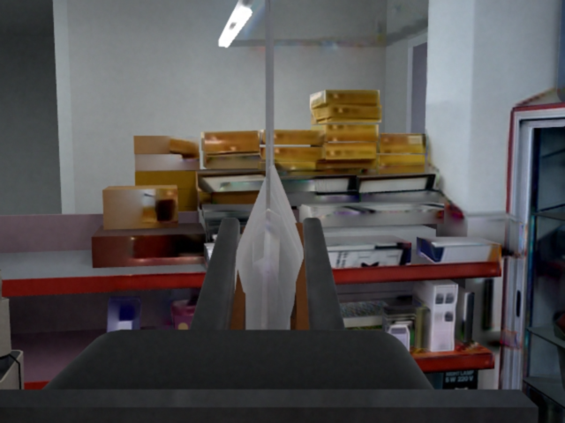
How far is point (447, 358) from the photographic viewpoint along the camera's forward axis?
1.991m

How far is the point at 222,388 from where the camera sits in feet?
0.103

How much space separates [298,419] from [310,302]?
79 mm

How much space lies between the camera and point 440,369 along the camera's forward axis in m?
1.990

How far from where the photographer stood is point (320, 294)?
0.105m

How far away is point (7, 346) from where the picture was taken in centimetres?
86.0

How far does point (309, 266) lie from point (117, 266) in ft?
6.234

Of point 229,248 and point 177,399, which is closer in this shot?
point 177,399

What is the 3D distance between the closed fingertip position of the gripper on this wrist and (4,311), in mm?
831

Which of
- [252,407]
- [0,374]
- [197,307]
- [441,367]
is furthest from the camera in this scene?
[441,367]

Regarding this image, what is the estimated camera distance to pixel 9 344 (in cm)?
86.4

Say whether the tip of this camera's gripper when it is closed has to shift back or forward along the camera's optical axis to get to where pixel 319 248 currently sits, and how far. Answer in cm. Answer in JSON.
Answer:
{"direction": "back", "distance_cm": 1.8}

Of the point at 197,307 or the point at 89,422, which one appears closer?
the point at 89,422

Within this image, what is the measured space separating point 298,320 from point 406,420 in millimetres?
75

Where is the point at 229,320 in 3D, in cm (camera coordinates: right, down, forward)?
(-0.9, 2.0, 10.6)

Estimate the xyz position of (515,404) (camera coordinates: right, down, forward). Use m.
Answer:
(0.010, 0.008, 0.025)

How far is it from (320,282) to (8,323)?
0.870 metres

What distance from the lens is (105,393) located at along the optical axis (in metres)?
0.027

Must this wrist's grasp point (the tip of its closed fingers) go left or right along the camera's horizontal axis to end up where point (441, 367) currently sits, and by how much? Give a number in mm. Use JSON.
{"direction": "right", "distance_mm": 541}

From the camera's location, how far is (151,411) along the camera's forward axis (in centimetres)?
2.5

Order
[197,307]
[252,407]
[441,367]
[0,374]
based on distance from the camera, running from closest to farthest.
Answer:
1. [252,407]
2. [197,307]
3. [0,374]
4. [441,367]

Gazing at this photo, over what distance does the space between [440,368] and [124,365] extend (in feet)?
6.879

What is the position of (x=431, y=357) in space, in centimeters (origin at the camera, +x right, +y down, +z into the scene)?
(50.1, 49.2, 198.1)

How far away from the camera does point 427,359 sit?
197.9 centimetres

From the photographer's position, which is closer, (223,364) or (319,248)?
(223,364)

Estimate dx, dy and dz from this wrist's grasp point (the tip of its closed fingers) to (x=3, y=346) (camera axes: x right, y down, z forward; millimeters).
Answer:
(-401, 183, 718)
